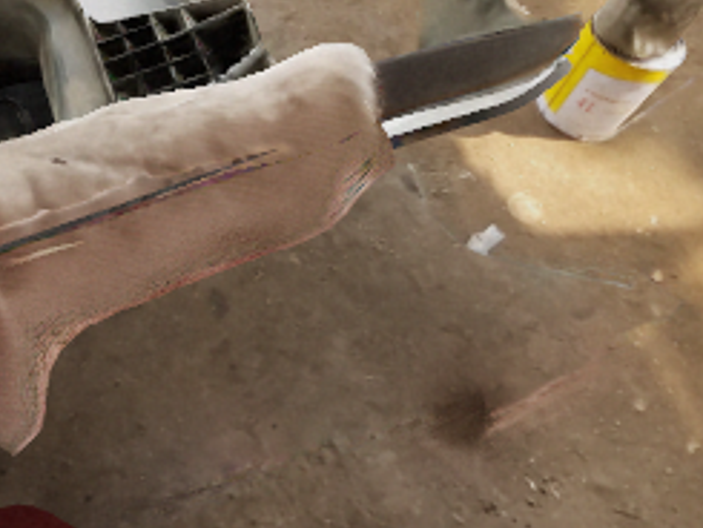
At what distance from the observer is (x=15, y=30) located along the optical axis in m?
0.401

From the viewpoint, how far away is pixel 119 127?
5.02 inches

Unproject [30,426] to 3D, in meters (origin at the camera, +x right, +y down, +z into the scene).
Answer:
(-0.074, 0.038, 0.148)

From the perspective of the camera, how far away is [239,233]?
146mm

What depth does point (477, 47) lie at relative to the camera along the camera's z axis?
15.7 cm

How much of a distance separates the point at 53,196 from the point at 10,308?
0.083 ft

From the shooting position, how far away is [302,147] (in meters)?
0.138

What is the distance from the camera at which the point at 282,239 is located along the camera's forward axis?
155 millimetres

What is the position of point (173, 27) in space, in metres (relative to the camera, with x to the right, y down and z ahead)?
(-0.110, -0.147, 0.396)

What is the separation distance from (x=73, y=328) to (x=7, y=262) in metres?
0.024

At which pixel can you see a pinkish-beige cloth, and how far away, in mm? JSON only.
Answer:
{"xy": [314, 121], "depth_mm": 136}

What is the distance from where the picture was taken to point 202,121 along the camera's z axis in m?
0.128

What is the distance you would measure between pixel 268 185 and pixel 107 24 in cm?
30.1

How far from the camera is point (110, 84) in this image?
1.221ft
